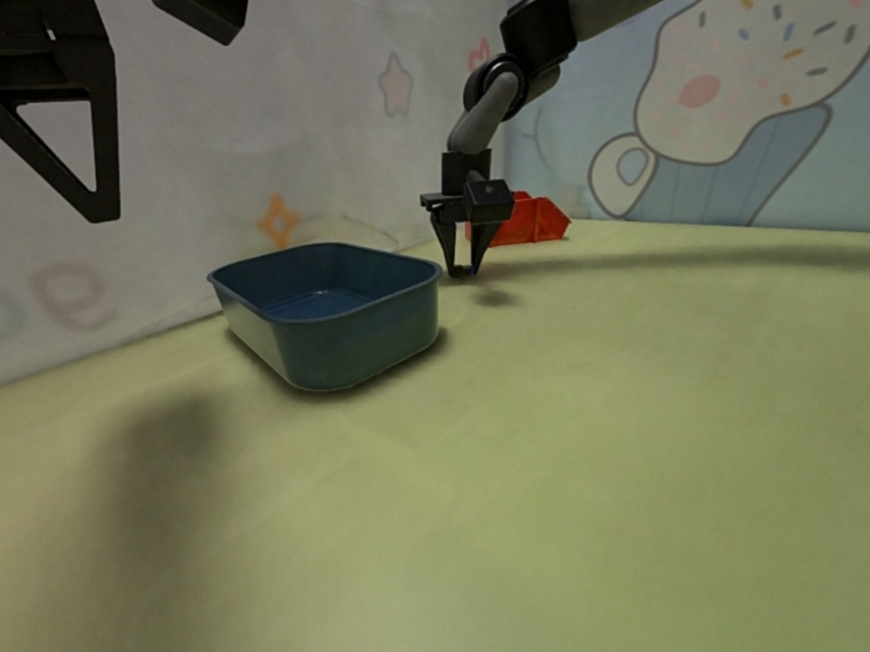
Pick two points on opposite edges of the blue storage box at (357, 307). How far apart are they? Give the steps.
Actual span ≈ 19.5 cm
Edges: (239, 337), (438, 287)
Span in pixels = √((438 - 239)² + (337 - 287)²) = 205 px
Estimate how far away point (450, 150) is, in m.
0.41
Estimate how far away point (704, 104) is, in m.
0.52
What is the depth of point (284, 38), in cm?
39.5
